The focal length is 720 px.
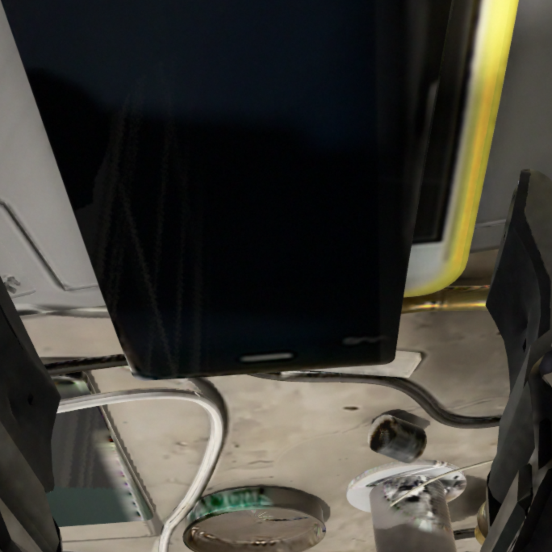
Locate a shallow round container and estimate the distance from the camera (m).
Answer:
(260,530), 0.329 m

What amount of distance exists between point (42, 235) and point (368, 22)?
10.0 cm

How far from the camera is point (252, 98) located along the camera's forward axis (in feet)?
0.393

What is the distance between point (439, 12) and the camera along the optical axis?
0.110 meters

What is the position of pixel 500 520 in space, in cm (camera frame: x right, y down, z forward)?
(2.7, 3.0, 8.8)

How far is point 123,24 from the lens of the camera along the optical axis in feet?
0.355

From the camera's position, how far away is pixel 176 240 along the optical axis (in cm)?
14.5

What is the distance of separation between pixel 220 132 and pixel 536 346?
6.3 cm

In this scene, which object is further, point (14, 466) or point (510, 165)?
point (510, 165)

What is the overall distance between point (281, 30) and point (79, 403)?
0.131 m

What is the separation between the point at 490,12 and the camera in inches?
4.63

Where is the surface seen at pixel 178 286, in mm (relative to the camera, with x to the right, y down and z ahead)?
(-21, 2, 156)

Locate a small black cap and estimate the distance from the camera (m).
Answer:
[384,433], 0.249 m

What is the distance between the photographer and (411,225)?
0.146 meters

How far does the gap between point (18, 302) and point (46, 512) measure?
0.095 meters

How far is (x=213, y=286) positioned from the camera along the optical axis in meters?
0.157

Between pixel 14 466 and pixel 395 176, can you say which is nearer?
pixel 14 466

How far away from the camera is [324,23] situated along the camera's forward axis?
0.361 feet

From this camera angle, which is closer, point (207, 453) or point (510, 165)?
point (510, 165)
